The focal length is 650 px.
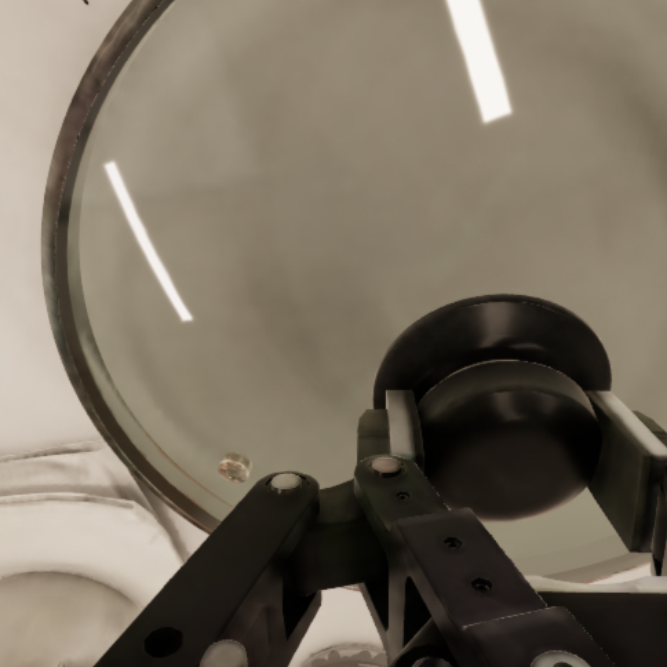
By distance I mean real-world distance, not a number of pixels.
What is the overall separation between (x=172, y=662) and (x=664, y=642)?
0.061 metres

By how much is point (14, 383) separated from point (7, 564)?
0.100 metres

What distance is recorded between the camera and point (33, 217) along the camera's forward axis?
0.742 feet

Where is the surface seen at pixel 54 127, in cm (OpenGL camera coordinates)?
(-8.9, 6.6, -20.9)

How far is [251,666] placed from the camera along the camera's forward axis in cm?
9.4

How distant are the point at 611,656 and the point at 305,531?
0.162ft

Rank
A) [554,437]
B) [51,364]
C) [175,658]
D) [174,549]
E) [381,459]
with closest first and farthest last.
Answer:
[175,658], [381,459], [554,437], [51,364], [174,549]

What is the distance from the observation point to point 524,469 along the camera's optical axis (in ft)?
0.474

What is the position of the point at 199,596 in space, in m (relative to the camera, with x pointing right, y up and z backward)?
(-0.018, -0.036, -0.088)

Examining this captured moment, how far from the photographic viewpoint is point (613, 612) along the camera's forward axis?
0.086 meters

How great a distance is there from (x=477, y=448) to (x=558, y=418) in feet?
0.061

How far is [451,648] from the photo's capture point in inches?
3.04

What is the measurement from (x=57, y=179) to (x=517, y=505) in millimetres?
135

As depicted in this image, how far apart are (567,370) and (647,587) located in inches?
2.86

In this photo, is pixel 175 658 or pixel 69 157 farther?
pixel 69 157

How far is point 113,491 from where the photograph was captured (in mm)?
288

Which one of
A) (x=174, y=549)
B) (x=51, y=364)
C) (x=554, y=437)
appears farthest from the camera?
(x=174, y=549)

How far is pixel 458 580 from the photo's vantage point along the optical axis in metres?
0.083

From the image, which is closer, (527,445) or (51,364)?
(527,445)

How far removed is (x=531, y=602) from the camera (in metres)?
0.079

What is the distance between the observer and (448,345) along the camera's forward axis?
0.155 m

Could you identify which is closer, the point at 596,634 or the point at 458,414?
the point at 596,634

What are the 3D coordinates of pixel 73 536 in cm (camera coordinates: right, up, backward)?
(-11.6, -9.1, -29.2)
